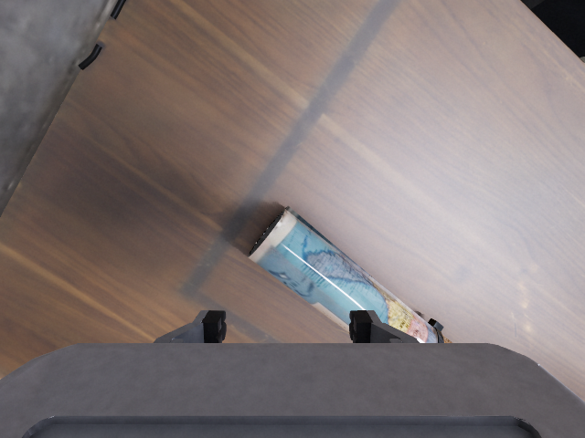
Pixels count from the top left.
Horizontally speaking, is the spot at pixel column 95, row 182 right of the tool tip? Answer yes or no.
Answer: No.
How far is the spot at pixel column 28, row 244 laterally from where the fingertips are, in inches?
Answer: About 12.2 in left, I think.
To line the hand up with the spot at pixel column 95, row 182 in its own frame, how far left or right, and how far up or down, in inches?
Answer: You'd move 8.7 in left and 3.3 in up.
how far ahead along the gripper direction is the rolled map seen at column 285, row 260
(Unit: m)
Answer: I'd say 0.097 m.
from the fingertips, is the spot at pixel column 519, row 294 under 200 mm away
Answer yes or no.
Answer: No.
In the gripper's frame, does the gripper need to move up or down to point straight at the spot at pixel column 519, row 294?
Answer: Go down.
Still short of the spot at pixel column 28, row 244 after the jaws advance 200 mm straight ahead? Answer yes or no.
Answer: No.
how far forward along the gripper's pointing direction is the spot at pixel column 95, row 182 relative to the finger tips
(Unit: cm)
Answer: About 15.0 cm, forward only.
